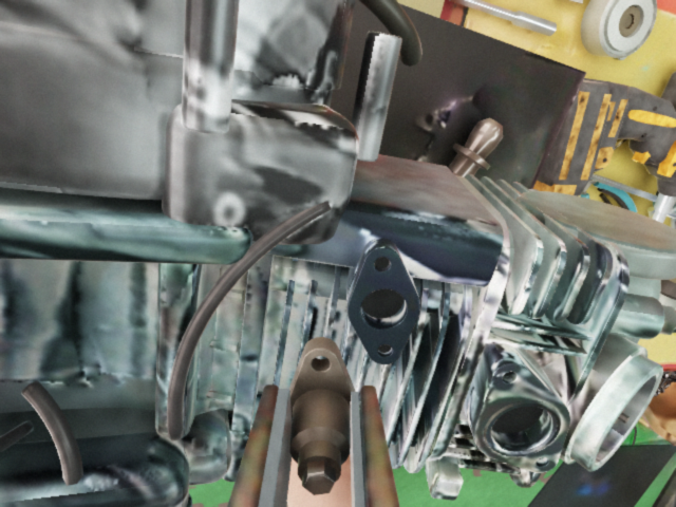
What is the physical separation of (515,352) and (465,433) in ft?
0.151

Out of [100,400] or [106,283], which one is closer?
[106,283]

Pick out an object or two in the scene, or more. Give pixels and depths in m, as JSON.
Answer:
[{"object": "stepped metal cylinder", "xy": [474, 144], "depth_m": 0.350}, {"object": "cam chain tensioner", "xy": [315, 386], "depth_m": 0.131}]

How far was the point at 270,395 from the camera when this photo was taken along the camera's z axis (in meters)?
0.121

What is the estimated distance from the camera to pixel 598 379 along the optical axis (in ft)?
0.595

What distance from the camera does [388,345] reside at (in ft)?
0.549

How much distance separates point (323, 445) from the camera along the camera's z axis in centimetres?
11.7

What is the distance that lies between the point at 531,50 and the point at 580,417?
0.461 metres

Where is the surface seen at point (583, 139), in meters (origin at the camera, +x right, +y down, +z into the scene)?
(0.263, -0.122, 0.499)

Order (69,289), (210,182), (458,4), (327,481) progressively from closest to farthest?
1. (327,481)
2. (210,182)
3. (69,289)
4. (458,4)

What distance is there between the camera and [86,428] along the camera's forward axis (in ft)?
0.578

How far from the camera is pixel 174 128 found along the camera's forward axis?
0.129 metres

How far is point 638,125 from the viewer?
0.542 meters

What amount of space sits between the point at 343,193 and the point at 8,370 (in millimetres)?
137

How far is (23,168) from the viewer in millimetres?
126

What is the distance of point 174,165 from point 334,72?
6.7cm

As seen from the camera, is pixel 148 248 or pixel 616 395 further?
pixel 616 395

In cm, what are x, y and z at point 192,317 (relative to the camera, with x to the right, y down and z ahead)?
(-4.7, 2.1, 15.1)
